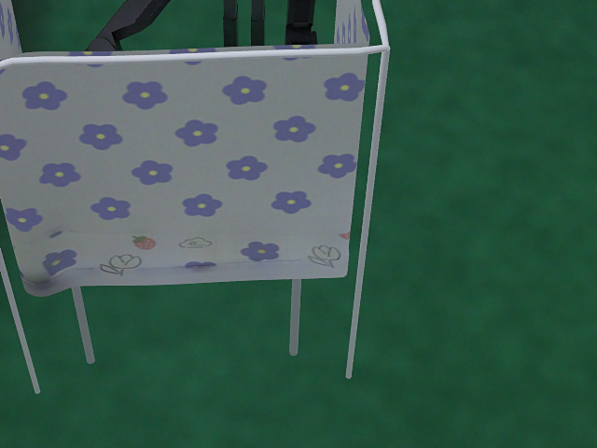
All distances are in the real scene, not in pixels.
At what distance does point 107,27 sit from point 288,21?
604 mm

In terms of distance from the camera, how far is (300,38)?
4.663 metres

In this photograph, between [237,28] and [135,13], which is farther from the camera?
[237,28]

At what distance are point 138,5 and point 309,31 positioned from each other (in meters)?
0.623

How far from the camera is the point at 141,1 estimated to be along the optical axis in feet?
14.283

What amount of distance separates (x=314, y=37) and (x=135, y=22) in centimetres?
64.6

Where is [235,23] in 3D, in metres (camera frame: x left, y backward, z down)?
(0.214, -4.719, -0.680)

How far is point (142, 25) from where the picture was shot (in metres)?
4.389

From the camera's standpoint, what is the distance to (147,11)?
4.354m

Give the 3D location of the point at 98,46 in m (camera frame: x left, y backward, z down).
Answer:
(0.624, -4.330, -0.554)

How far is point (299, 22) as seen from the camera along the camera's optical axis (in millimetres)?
4551

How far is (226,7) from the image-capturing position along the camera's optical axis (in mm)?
4657

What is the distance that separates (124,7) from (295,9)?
0.551m

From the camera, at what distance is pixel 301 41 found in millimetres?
4663

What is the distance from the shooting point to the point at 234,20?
15.439ft

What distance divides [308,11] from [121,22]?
1.987ft

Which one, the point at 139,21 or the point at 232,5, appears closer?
the point at 139,21

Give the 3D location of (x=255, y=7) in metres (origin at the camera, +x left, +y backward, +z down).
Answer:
(0.145, -4.653, -0.724)

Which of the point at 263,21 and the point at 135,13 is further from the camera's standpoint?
the point at 263,21

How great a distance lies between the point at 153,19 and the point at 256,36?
49.1cm

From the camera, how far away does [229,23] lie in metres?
4.721
